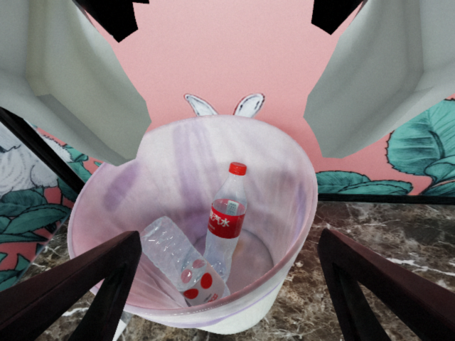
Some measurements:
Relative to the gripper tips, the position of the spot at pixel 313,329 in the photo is lower.
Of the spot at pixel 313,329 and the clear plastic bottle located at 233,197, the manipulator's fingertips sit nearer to the clear plastic bottle located at 233,197.
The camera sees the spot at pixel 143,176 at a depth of 0.313 metres.
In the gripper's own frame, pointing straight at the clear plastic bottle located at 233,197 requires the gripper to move down.
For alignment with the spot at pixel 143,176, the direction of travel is left.
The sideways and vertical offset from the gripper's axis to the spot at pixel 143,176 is 0.130 metres to the left and 0.062 metres down.
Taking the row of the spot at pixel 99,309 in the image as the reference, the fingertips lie above it.
